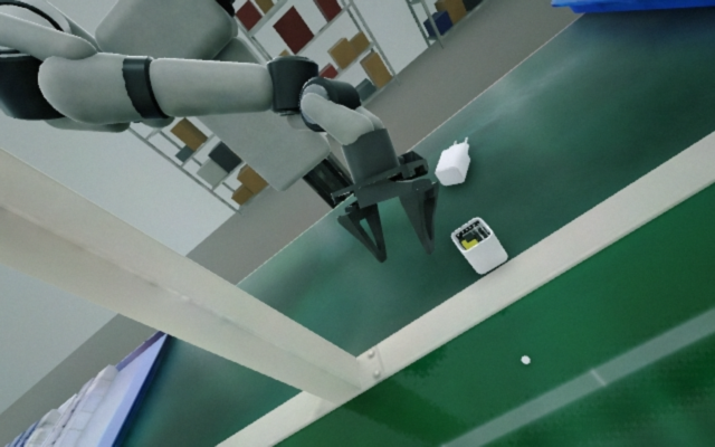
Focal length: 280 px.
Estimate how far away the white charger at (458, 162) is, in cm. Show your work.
Real span: about 4.6 cm
Edge pixels: (440, 157), (469, 165)
Apparent span = sqrt((469 - 440)^2 + (165 - 157)^2) = 30 px
Depth = focal length * real span / apparent span = 280 * 4.6 / 30 = 42.9 cm
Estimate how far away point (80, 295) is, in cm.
18.5
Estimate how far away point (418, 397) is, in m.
0.284
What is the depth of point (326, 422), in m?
0.328
